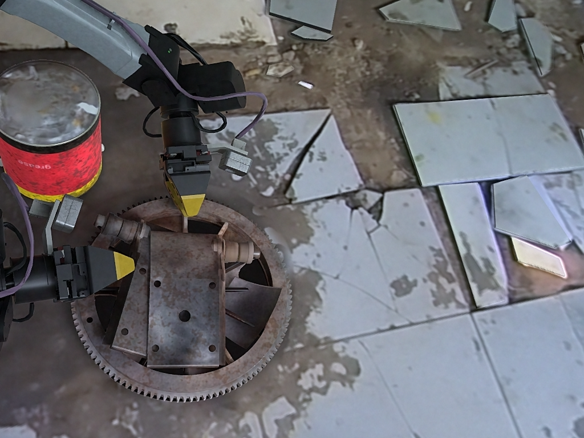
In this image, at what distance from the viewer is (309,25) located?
131.3cm

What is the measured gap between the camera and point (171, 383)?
863mm

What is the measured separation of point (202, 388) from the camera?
870 millimetres

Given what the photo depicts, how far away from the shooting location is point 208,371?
904mm

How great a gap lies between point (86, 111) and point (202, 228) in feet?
0.849

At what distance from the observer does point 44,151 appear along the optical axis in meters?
0.874

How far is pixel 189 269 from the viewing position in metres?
0.914

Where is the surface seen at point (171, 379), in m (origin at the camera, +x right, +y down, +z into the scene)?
(-0.164, 0.219, 0.866)

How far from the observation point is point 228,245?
95.7 centimetres

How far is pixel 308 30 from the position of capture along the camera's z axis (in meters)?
1.301

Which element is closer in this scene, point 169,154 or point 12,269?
point 12,269

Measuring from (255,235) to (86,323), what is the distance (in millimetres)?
284

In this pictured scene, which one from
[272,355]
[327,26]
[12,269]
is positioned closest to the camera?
[12,269]

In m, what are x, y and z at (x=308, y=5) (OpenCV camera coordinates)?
(0.034, -0.448, 1.333)

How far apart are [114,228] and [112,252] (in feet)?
0.452

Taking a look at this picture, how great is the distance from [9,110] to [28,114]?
25 millimetres

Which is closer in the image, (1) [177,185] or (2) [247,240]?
(1) [177,185]
